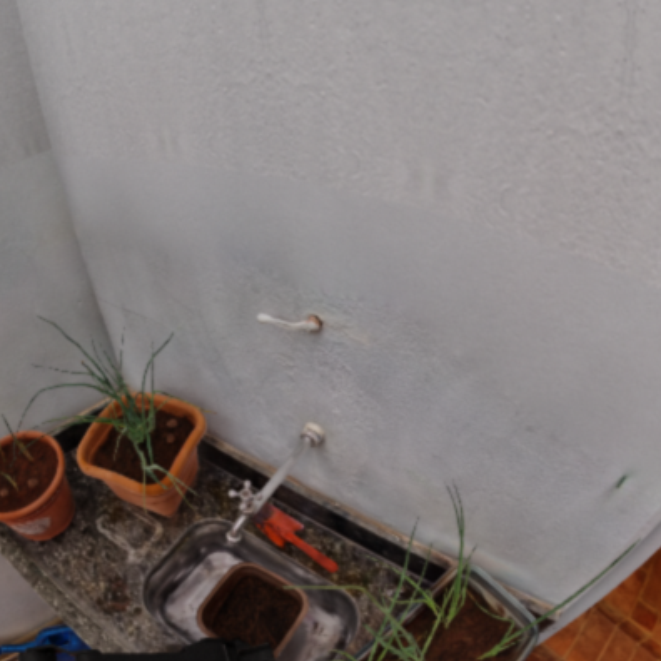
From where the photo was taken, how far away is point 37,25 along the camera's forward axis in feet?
2.046

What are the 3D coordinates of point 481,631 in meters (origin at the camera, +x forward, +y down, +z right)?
(0.729, 0.541, 0.318)

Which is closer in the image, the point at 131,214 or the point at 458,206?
the point at 458,206

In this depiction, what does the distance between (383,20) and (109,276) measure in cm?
80.6

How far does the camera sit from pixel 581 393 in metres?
0.564

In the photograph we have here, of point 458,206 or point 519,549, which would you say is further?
point 519,549

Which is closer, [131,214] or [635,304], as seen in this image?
[635,304]

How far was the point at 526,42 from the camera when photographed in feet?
1.256

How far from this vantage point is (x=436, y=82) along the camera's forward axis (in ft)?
1.483

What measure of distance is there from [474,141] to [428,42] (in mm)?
114

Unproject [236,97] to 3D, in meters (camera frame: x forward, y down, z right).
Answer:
(0.577, -0.319, -0.112)

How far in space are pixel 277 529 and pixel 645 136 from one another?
1018 mm

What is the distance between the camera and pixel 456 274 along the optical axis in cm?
57.3

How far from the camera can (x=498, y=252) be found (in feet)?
1.738

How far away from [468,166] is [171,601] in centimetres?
114.6

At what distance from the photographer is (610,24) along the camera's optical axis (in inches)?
13.03

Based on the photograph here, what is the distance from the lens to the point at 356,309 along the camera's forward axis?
26.94 inches

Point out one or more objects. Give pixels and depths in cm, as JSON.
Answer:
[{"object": "orange square pot", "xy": [122, 444], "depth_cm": 96.8}, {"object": "orange trowel", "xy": [274, 529], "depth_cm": 102.1}, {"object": "round terracotta pot", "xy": [55, 506], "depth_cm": 88.6}]
